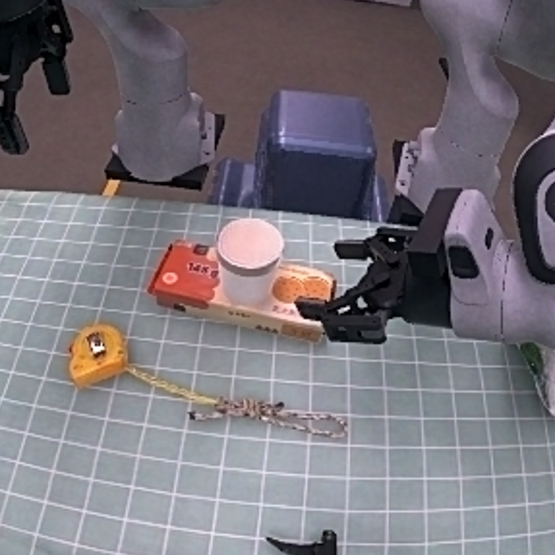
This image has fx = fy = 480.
The real-world distance between the yellow tape measure @ [105, 352] and point [461, 269] is approximately 39.9 centimetres.
The distance from the camera to the yellow tape measure @ [105, 352] comes out to 53.3 centimetres.
The actual distance between point [153, 47] and point [474, 256] is close to 50.1 centimetres.
Measured point to point, point [449, 116] and point [281, 186] are 36.4 centimetres apart.
The actual distance between point [167, 161] and point [316, 180] is close to 29.2 centimetres.
Point [449, 116] appears at a camera distance of 64.4 centimetres.
